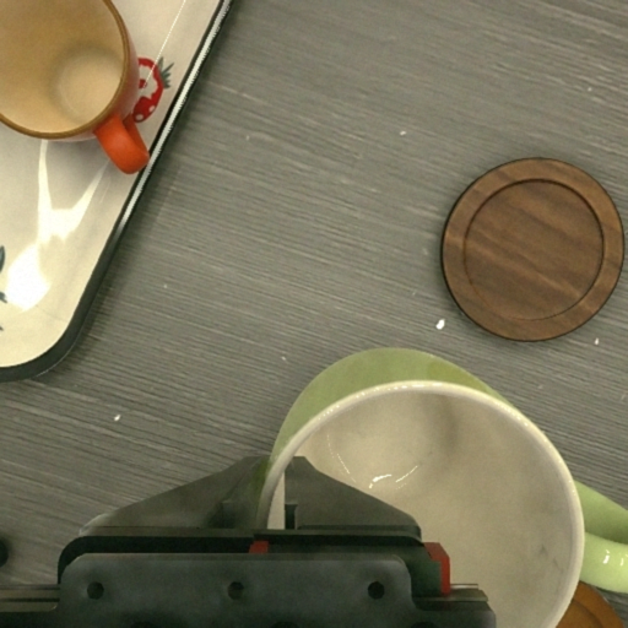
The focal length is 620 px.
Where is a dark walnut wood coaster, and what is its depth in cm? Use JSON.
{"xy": [494, 255], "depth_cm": 30.3}
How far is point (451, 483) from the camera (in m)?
0.234
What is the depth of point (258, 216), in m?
0.307
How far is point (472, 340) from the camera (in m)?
0.315
